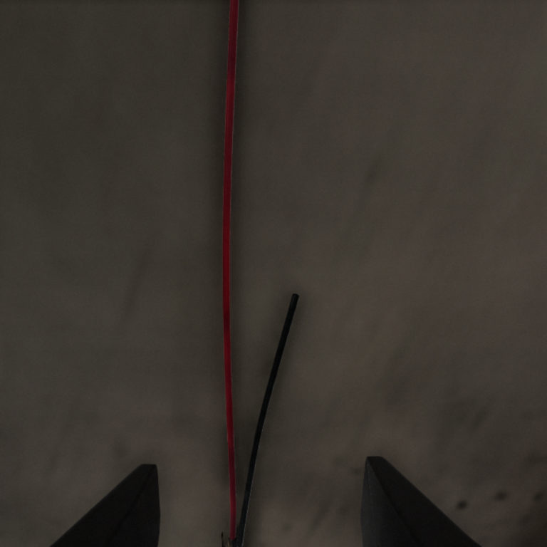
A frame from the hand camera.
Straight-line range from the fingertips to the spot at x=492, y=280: 2.2 inches.
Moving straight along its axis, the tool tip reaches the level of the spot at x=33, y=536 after 0.4 inches.
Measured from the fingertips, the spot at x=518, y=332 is 2.1 inches away.
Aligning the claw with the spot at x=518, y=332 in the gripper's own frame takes 1.8 inches right and 1.0 inches up.
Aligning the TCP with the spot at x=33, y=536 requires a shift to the left.
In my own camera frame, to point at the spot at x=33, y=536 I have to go down.
